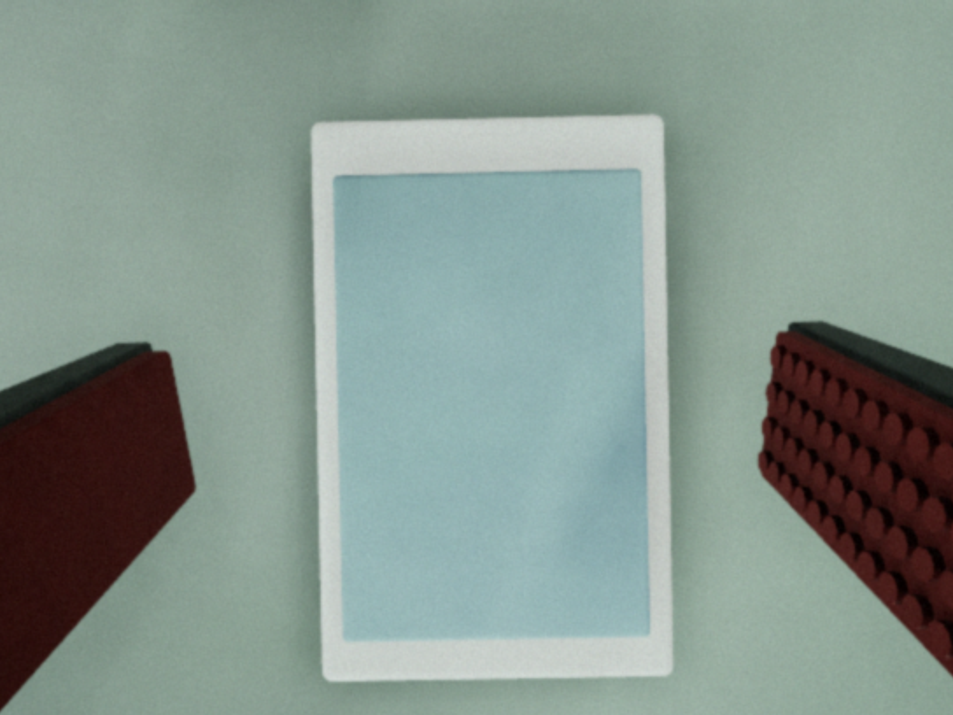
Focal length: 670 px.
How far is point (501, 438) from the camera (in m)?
0.121
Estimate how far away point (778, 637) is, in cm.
14.9
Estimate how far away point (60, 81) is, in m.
0.150
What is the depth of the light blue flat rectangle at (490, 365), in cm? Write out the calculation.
Real span: about 8.4 cm
Opposite edges: (487, 172), (495, 639)
Span in pixels = sqrt((495 - 487)^2 + (639 - 172)^2) = 467 px
Distance from the camera = focal length * real span / span in pixels = 670 * 8.4 / 467 = 12.1 cm
